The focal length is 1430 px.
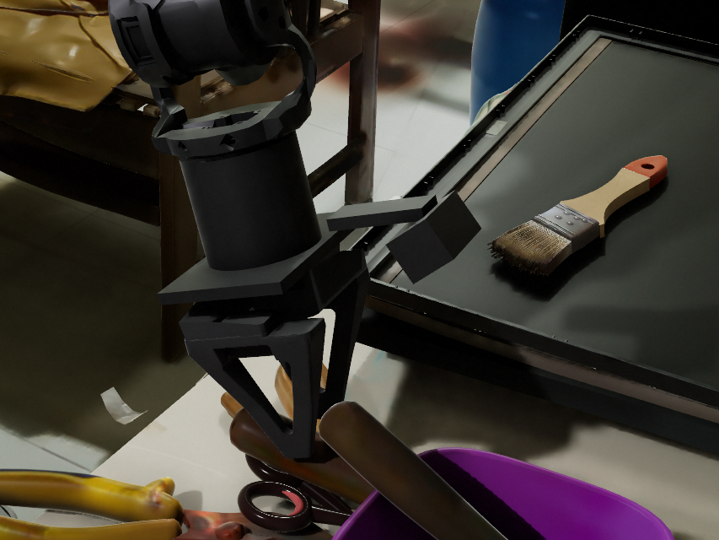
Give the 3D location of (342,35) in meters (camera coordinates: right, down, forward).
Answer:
(-0.026, -0.360, 2.184)

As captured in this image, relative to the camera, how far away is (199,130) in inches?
26.25

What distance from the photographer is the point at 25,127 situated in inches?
78.24

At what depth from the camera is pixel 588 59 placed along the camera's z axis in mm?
1084

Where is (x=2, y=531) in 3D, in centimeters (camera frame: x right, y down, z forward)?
(-17.1, 12.4, 68.1)

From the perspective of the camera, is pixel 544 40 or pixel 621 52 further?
pixel 544 40

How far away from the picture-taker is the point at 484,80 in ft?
7.972

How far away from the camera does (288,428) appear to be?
700 millimetres

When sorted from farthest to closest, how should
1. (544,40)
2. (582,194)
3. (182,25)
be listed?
(544,40)
(582,194)
(182,25)

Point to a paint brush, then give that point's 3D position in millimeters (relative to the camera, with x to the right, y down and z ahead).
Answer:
[564,231], at (121, -23, 844)

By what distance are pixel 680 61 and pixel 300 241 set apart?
524 mm

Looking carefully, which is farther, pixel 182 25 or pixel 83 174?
pixel 83 174

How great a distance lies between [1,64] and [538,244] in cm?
128.7

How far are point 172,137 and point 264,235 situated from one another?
0.208 ft

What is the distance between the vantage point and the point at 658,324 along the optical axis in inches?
31.31

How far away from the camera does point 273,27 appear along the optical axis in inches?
25.17

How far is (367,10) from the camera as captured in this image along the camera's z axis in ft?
7.318

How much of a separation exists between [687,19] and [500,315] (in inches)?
21.80
